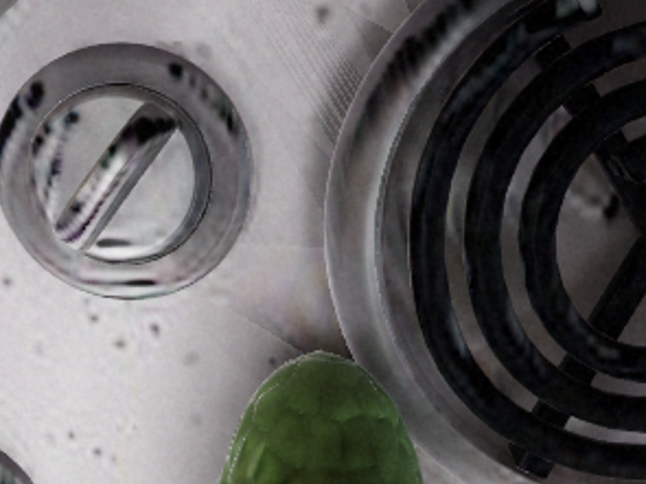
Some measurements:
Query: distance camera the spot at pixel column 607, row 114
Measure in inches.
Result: 6.0 inches.
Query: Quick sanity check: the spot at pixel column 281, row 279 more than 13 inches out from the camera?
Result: no
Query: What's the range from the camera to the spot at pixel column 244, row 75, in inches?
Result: It's roughly 6.6 inches from the lens.
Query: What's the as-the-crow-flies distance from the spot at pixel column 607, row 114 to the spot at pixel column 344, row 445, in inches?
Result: About 3.1 inches apart.
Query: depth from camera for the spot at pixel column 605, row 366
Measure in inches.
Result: Estimated at 6.3 inches.
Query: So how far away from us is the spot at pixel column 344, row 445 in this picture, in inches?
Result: That's 5.8 inches.
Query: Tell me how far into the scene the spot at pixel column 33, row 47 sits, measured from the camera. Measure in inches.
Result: About 6.6 inches.
